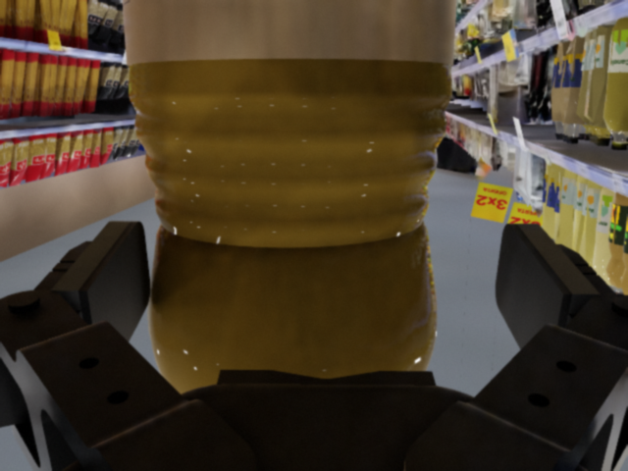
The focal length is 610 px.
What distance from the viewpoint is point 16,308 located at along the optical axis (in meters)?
0.099

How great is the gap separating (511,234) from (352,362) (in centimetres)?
4.6

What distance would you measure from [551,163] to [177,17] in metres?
1.911

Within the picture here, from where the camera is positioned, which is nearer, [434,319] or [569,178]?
[434,319]

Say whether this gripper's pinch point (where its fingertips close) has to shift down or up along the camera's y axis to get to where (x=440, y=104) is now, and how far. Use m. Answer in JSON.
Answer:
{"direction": "up", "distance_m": 0.032}

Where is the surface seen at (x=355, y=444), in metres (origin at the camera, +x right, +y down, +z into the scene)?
(0.005, 0.025, 0.074)

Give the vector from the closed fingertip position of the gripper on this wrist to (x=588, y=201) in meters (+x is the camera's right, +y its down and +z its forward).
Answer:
(0.677, -0.087, 1.356)

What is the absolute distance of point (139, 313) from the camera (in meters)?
0.142

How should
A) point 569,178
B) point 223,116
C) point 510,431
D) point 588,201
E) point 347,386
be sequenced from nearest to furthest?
point 510,431 < point 347,386 < point 223,116 < point 588,201 < point 569,178

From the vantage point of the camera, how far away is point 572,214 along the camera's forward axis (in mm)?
1676

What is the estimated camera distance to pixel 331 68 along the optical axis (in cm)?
11.5

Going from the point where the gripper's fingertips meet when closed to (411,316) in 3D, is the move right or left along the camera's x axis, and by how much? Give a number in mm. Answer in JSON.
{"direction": "right", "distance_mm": 20}

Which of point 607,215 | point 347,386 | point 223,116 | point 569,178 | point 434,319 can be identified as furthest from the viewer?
point 569,178

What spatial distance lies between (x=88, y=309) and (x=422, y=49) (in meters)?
0.082

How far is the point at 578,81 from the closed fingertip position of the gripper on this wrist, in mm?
1760

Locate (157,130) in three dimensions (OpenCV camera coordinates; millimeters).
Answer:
(-33, -22, 128)

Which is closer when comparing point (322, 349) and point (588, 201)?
point (322, 349)

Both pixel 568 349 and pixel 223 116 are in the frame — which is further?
pixel 223 116

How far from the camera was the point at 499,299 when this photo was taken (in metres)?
0.146

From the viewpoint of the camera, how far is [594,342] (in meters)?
0.084

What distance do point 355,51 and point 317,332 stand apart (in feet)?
0.186

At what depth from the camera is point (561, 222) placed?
5.624ft

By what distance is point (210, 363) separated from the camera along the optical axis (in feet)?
0.431

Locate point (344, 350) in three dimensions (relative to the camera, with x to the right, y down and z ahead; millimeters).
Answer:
(7, 25, 130)

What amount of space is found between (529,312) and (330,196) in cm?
4.8

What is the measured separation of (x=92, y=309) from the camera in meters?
0.112

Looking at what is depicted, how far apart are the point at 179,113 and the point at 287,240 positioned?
0.034m
